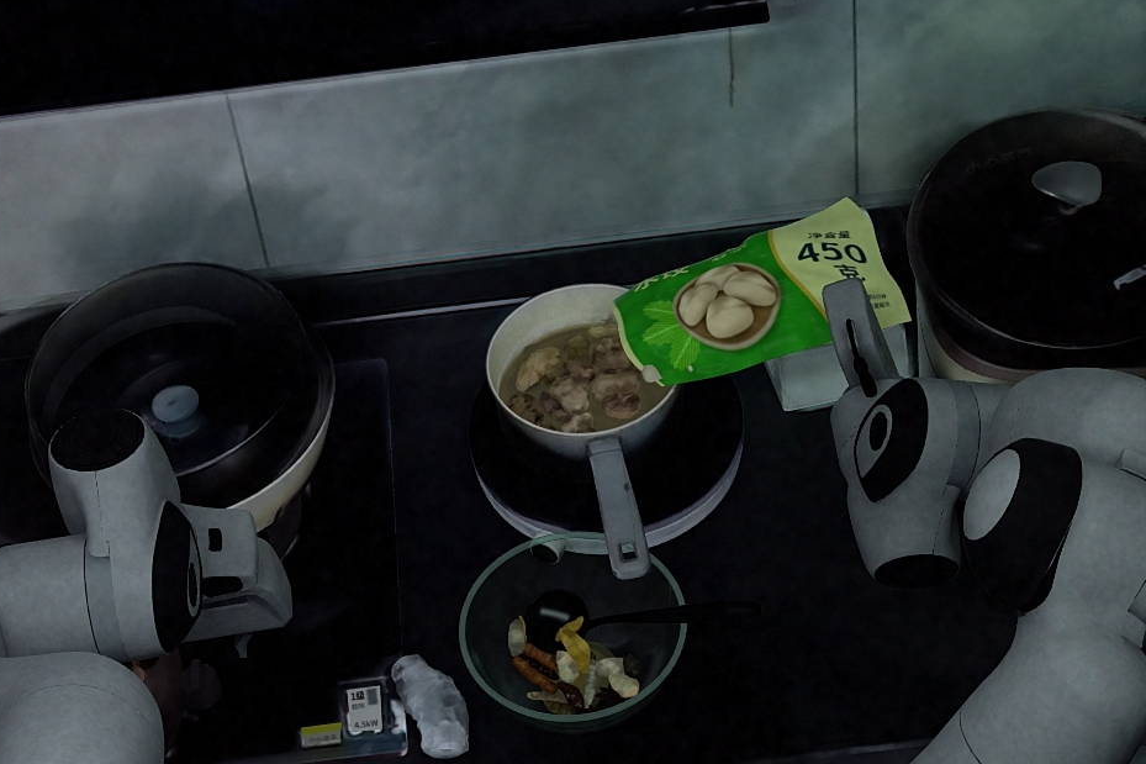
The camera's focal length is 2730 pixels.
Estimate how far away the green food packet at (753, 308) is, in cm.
247.8
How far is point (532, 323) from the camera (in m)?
2.637
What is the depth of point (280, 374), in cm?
264.0
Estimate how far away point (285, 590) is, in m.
2.133
